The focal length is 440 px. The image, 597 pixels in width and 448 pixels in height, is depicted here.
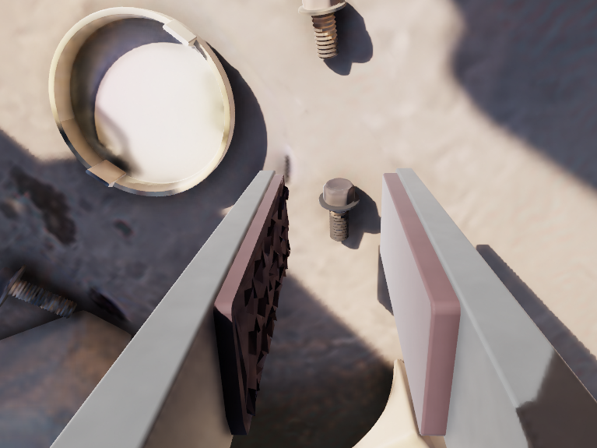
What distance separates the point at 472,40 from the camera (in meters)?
0.11

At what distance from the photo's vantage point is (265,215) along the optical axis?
7.3 cm

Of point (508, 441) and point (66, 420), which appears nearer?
point (508, 441)

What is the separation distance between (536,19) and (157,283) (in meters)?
0.13

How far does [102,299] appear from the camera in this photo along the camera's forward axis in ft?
0.50

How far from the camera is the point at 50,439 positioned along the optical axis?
12.7 cm

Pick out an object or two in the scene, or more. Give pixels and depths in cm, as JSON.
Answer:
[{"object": "small round cap", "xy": [150, 138], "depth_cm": 12.7}, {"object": "small bolt", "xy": [335, 201], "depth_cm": 12.1}]

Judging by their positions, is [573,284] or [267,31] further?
[573,284]

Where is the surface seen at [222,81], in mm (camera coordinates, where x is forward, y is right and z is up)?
(113, -19, 36)

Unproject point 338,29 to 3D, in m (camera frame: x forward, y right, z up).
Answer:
(0.114, 0.010, 0.050)

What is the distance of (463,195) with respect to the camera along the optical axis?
0.417 feet

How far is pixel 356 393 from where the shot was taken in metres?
0.16

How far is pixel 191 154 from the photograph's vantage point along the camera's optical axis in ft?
0.42

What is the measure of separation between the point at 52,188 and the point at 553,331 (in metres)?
0.17

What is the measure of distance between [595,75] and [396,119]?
0.171 feet

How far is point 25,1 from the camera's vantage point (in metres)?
0.12

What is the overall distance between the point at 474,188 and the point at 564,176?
26mm

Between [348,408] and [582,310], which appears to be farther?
[348,408]
